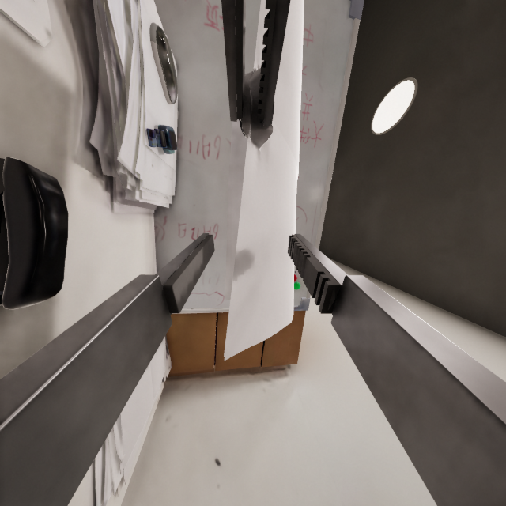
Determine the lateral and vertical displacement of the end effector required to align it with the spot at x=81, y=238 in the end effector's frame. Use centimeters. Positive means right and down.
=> (-23.0, 3.0)
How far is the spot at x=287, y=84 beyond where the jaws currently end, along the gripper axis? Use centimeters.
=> 6.0
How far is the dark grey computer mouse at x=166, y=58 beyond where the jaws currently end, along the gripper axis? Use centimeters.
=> 27.8
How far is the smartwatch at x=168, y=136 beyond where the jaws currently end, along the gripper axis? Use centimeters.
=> 25.0
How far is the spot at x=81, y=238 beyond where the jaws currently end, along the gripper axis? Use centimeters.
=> 10.4
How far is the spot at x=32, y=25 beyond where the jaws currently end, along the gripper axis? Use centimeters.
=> 12.5
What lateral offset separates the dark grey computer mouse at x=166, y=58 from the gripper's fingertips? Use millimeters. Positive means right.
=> -144
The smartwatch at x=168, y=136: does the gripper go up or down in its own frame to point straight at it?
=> up
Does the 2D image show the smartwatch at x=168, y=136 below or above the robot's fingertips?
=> above
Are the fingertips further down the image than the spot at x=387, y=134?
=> yes
